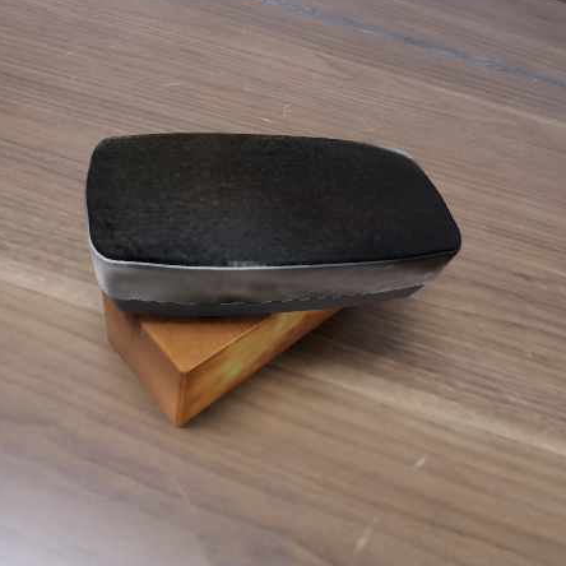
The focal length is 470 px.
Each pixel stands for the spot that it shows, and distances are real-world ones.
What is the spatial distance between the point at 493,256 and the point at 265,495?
0.178 metres

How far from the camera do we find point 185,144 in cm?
14.8

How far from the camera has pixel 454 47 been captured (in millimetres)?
435

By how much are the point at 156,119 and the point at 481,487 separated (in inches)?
9.54

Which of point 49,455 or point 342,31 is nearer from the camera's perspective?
point 49,455

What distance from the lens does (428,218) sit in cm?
15.1

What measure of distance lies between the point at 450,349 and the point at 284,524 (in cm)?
10.6

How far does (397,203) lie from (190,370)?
8.3 cm

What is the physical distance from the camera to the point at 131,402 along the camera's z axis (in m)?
0.160

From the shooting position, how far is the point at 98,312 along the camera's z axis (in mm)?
180

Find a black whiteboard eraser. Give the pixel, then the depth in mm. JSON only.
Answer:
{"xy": [355, 235], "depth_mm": 138}

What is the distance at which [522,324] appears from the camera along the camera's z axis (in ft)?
0.747

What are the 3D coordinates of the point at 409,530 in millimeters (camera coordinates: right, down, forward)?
(41, 81, 155)

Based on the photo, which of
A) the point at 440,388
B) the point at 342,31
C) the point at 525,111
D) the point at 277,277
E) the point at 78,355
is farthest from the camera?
the point at 342,31

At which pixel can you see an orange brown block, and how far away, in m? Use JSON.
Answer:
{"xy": [196, 344], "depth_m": 0.135}

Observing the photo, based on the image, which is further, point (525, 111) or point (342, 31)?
point (342, 31)

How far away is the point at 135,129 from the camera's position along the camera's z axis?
259mm

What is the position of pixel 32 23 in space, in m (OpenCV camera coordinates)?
(-0.167, -0.173, 0.307)

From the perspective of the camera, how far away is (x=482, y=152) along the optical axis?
0.325 meters
